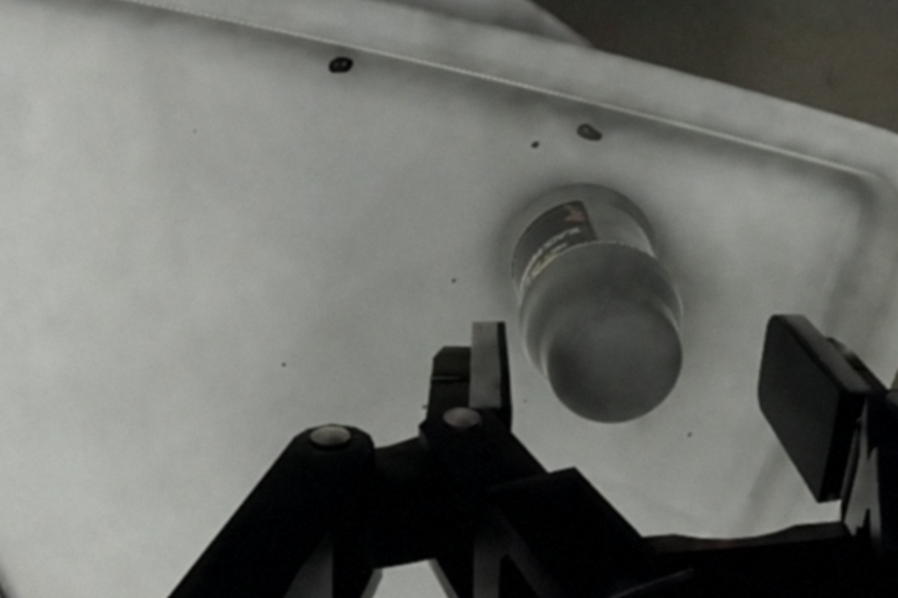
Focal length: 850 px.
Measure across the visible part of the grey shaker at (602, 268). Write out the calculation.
Physical size ≈ 4.2 cm
Opposite edges: (513, 299), (657, 250)
Size in the image = √((657 − 513)² + (299 − 250)²) = 152 px
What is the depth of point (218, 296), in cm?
24.2
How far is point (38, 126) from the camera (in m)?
0.23
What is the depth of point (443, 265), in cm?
23.8
